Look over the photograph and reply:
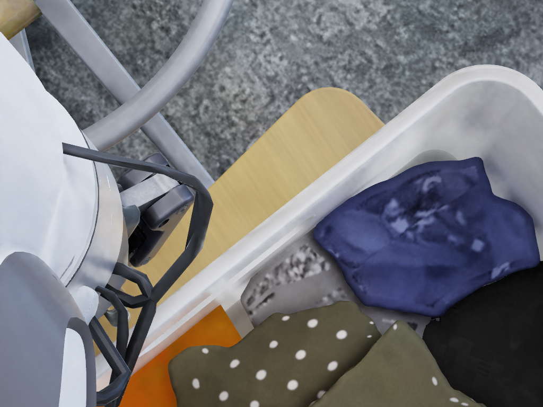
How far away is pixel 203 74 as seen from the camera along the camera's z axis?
133.3cm

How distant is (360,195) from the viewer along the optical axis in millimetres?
553

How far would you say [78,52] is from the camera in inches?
46.67

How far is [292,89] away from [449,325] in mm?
799

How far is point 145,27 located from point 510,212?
83.9cm

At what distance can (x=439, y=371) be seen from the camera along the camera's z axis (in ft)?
1.637

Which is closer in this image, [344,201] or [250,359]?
[250,359]

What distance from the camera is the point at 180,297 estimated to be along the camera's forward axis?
0.462m

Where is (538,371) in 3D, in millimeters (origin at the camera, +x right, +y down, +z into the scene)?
(123, 78, 542)

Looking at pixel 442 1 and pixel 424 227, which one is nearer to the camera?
pixel 424 227

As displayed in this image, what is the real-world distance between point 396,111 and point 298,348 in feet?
2.758

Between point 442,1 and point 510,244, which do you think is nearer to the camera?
point 510,244

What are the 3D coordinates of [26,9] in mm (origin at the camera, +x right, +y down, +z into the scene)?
(-90, -71, 430)

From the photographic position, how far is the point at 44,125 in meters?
0.309

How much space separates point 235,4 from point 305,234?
0.826 meters

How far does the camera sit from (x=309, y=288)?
1.800 ft

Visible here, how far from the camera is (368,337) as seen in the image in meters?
0.510
